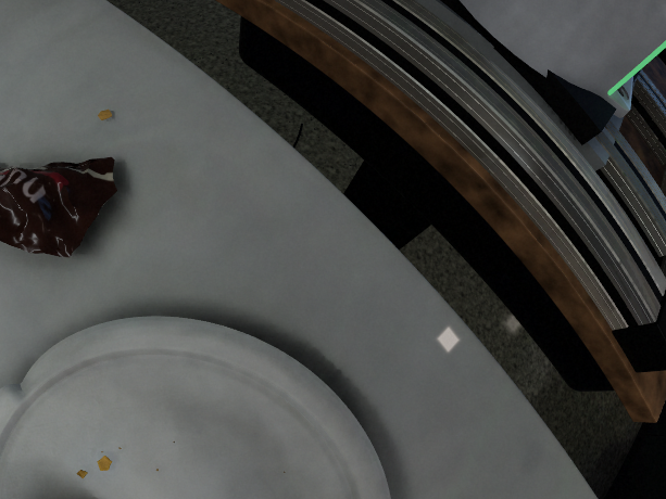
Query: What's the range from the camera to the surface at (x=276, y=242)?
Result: 14.2 centimeters
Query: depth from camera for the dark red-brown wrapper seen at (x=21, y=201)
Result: 10.4 centimeters
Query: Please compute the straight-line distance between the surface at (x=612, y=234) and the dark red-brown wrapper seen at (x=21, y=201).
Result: 28.8 centimeters
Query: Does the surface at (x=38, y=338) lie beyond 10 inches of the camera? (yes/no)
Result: no
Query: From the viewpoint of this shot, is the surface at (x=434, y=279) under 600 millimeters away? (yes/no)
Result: no
